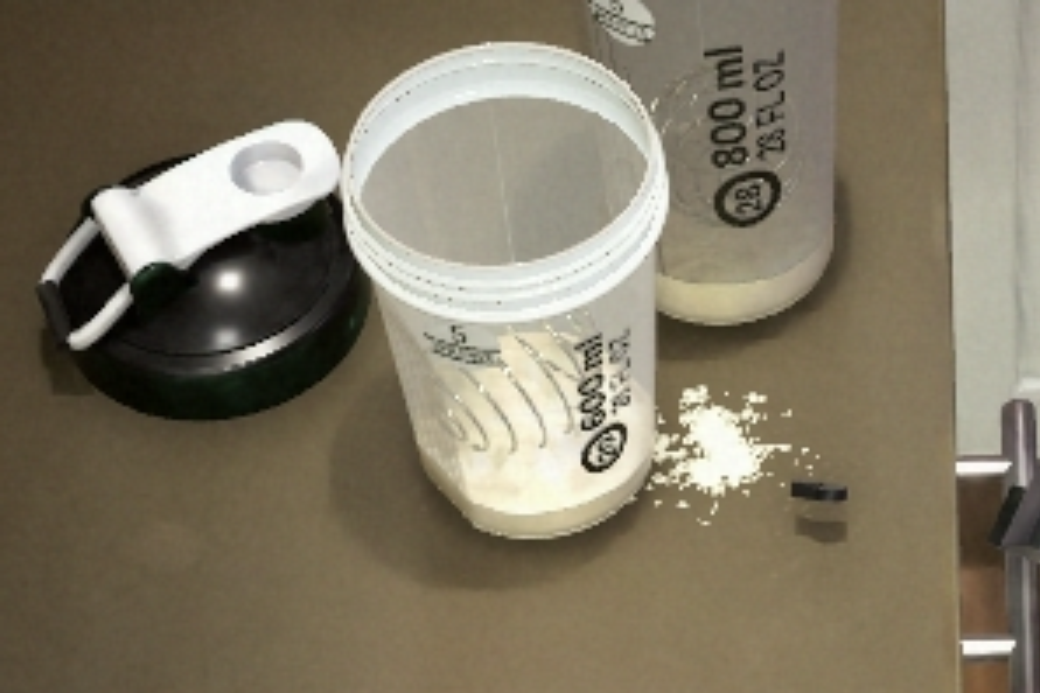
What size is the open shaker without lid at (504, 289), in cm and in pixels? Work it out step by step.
Physical size: about 14.9 cm
Edges: (504, 42), (504, 535)
Size in pixels = 535 - 42 = 493 px
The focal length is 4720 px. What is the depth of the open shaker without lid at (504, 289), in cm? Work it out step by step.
Depth = focal length * physical size / size in pixels = 4720 * 14.9 / 493 = 142.7 cm
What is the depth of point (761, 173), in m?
1.41
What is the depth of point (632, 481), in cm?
141.7
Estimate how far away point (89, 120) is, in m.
1.53
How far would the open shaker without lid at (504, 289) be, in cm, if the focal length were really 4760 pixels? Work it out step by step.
Depth = focal length * physical size / size in pixels = 4760 * 14.9 / 493 = 143.9 cm
